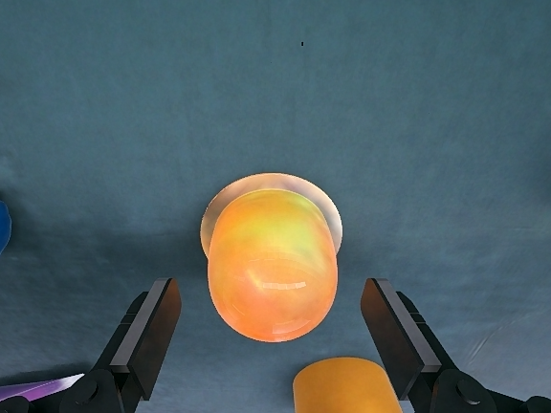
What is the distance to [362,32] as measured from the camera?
0.319 ft

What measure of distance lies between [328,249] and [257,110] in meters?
0.073

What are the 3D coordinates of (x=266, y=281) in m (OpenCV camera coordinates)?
(-0.004, 0.028, 0.087)

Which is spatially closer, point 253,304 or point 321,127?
point 253,304

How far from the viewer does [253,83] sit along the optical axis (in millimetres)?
103

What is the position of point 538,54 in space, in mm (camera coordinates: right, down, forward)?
(110, -65, 105)

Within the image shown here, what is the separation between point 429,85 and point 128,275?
204mm

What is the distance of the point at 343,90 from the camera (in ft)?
0.350

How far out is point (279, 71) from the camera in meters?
0.102

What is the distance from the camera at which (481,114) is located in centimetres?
11.5

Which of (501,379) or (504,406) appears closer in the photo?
(504,406)

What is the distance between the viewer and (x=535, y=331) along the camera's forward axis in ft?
0.641

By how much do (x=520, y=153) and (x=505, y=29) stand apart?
0.060m

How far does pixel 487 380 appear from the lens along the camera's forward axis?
0.228 meters

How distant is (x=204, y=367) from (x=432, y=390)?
0.659ft

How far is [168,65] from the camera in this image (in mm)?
98
